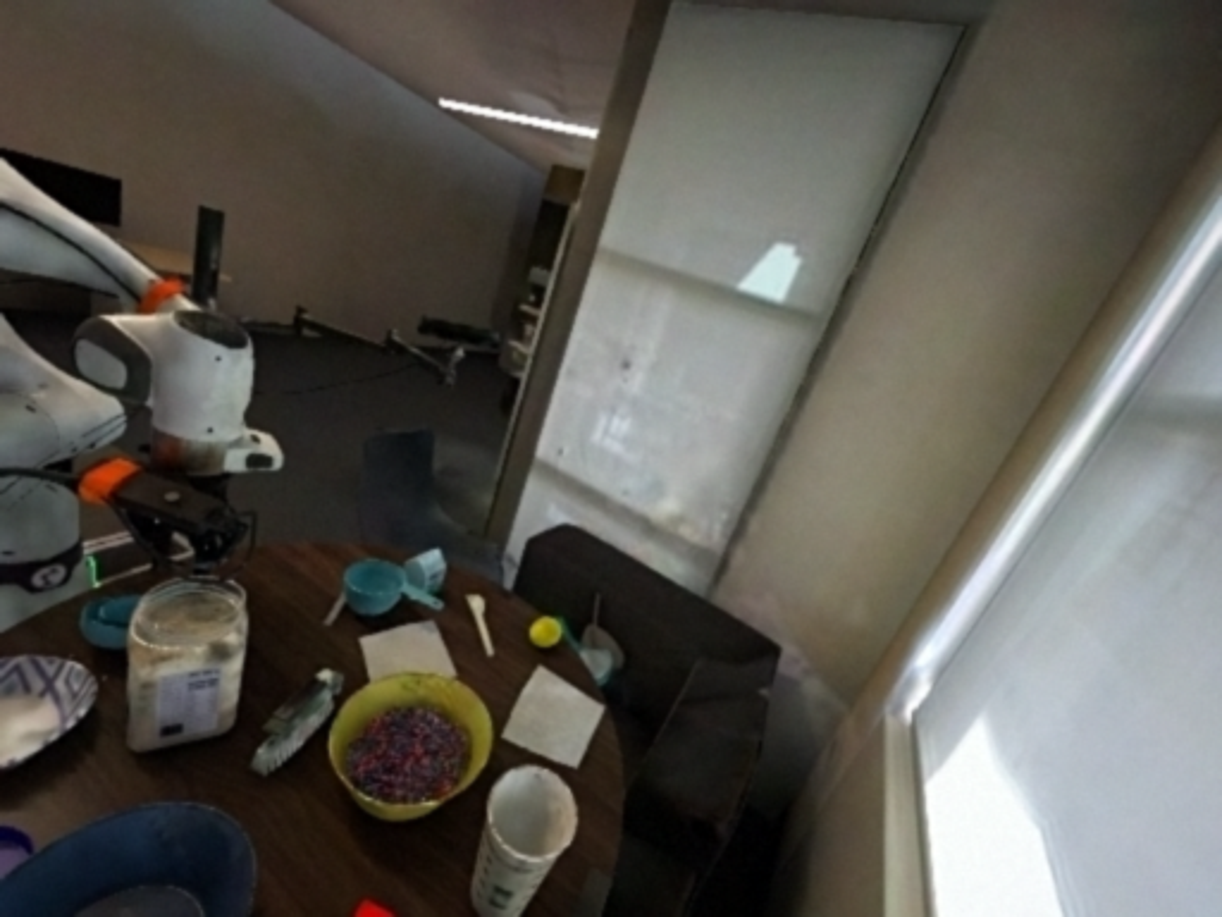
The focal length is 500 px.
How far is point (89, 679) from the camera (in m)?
0.534
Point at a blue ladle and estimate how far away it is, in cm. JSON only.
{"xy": [118, 638], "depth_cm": 58.5}
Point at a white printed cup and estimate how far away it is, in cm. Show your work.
Position in the image: (547, 803)
Endpoints: (482, 836), (562, 851)
Apparent size = sqrt((562 - 482)**2 + (851 - 836)**2) = 81 px
Real size ~ 7.6 cm
Depth = focal length * real size / apparent size = 500 * 7.6 / 81 = 46.9 cm
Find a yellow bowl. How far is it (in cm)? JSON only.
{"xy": [466, 703], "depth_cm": 64.5}
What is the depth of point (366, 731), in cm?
59.0
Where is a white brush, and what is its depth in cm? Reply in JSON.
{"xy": [297, 727], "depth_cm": 56.4}
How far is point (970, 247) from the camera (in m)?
1.451
